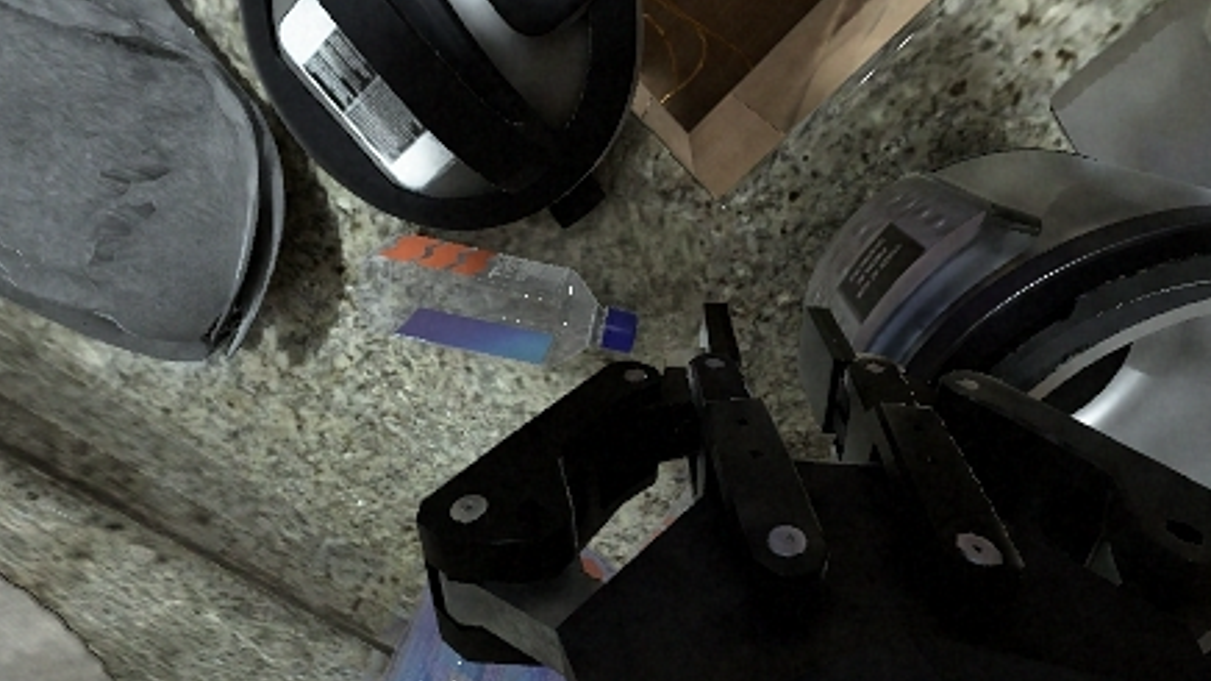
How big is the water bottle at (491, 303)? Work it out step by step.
Physical size ≈ 16.2 cm
Edge pixels: (358, 277), (605, 326)
Apparent size = √((605 − 358)² + (326 − 277)²) = 252 px
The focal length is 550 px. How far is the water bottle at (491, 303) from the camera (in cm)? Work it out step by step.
Distance from the camera = focal length × physical size ÷ apparent size = 550 × 16.2 ÷ 252 = 35.4 cm
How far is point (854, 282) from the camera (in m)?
0.29
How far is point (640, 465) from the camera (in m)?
0.12
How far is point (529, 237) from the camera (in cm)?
40.0
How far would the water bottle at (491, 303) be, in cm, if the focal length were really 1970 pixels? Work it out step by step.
Distance from the camera = focal length × physical size ÷ apparent size = 1970 × 16.2 ÷ 252 = 126.6 cm
